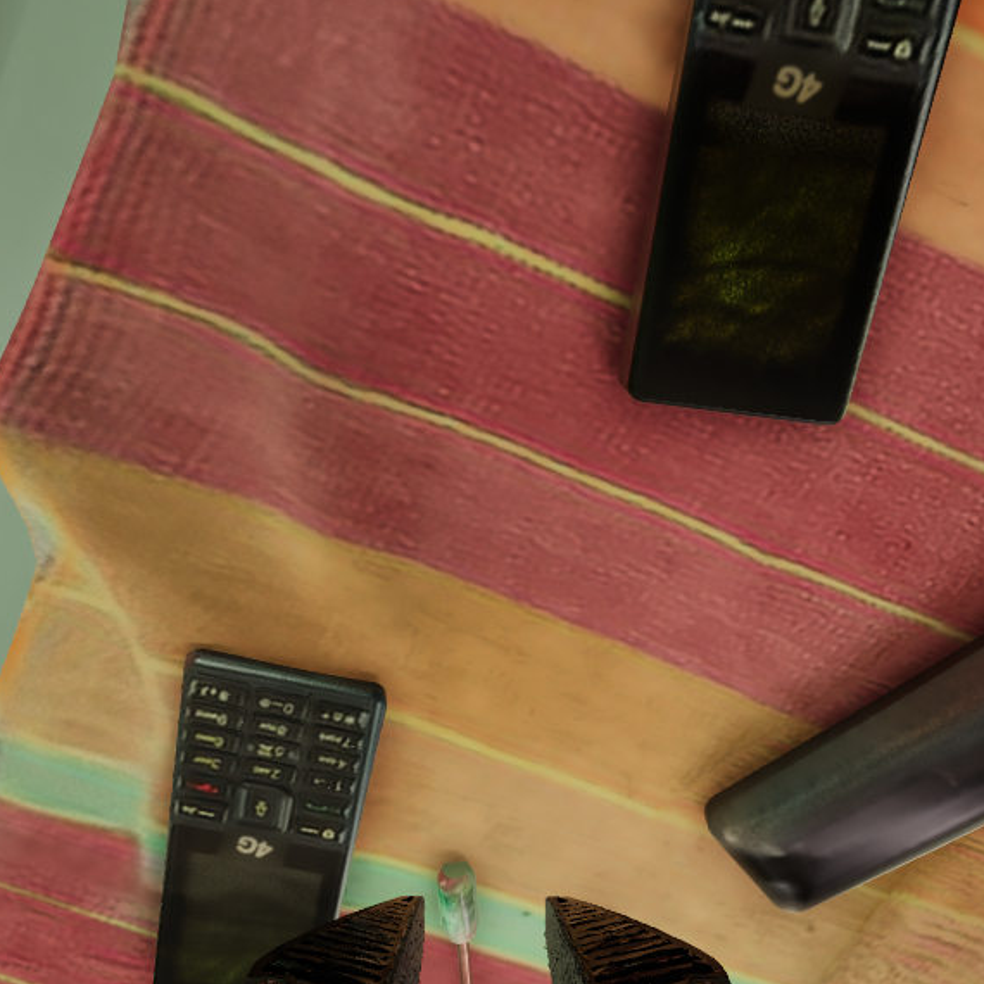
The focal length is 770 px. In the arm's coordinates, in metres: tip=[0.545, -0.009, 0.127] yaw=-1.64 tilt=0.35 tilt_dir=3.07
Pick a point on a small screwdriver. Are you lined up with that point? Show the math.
Small screwdriver: pixel (456, 915)
Spot straight below the gripper: (483, 796)
Offset right in the image ~ -0.008 m
Offset up in the image ~ -0.036 m
Image right, in the arm's axes = (cos(yaw), sin(yaw)) = (cos(-1.64), sin(-1.64)) = (-0.069, -0.998)
Image up, in the arm's axes = (-sin(yaw), cos(yaw)) = (0.998, -0.069)
Move = offset right * image right + offset up * image up = -0.008 * (-0.069, -0.998) + (-0.036) * (0.998, -0.069) = (-0.035, 0.010) m
Target = tip + move = (0.545, -0.009) + (-0.035, 0.010) = (0.510, 0.001) m
Length of the move = sqrt((-0.035)**2 + 0.010**2) = 0.036 m
Lined up (within 0.02 m)? 0.036 >= 0.02, so no
